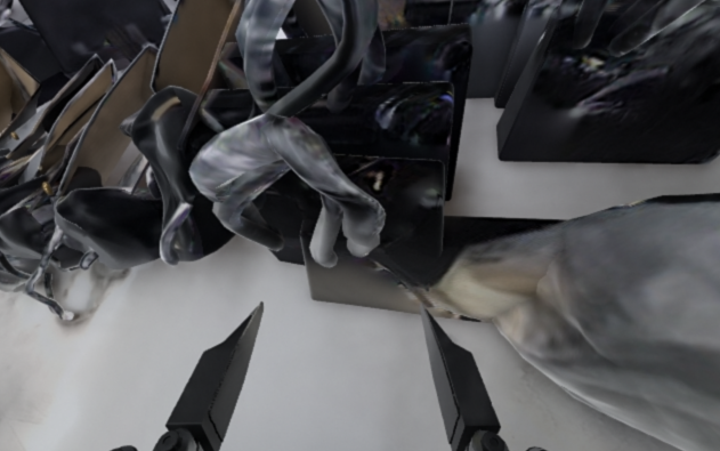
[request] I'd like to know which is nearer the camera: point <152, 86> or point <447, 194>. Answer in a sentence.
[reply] Point <152, 86> is closer to the camera.
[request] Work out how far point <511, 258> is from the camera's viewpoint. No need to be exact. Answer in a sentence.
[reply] Point <511, 258> sits about 25 centimeters away.
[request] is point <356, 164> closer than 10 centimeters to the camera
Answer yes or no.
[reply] no
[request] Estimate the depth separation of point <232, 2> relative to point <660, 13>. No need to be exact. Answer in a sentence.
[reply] The gap is 17 centimeters.
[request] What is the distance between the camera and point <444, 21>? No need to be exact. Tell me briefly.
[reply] Maybe 41 centimeters.
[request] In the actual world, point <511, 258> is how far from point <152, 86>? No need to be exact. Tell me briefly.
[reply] Close to 36 centimeters.
